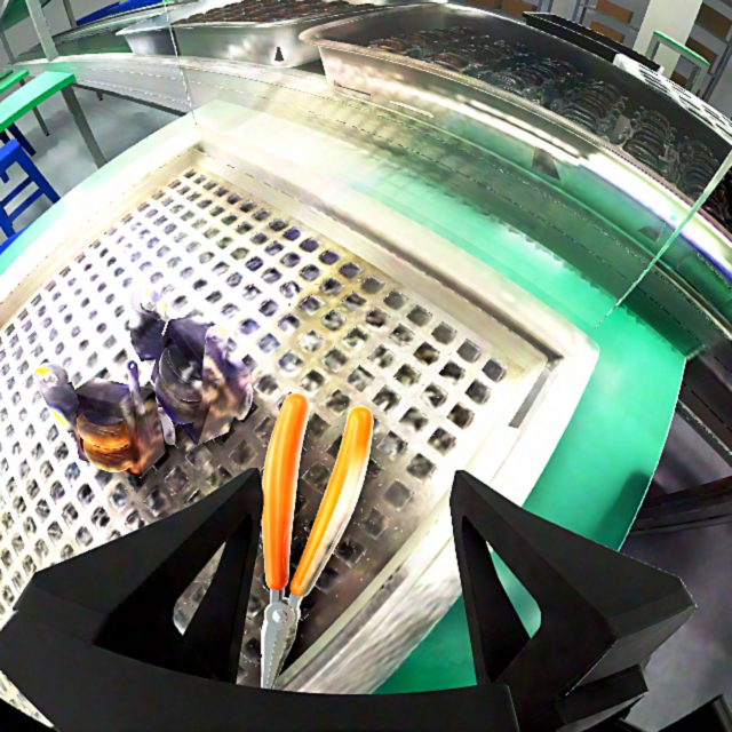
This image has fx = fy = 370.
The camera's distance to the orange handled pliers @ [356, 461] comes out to 15.3 centimeters.
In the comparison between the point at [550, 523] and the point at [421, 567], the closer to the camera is the point at [550, 523].
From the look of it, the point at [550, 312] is 19.6 centimeters from the camera.
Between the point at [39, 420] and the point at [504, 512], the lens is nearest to the point at [504, 512].
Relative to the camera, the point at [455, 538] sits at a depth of 10.2 centimeters.
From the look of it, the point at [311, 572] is 13.6 centimeters from the camera.
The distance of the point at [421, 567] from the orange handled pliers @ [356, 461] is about 5.6 centimeters.
